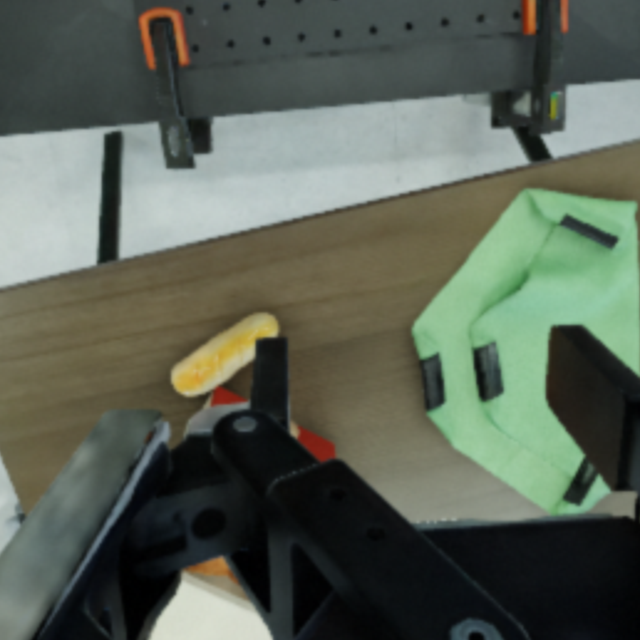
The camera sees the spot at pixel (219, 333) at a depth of 563 millimeters.
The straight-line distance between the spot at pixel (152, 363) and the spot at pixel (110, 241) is 514 millimeters.
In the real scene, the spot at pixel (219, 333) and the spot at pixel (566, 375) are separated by 429 millimeters, point to point.
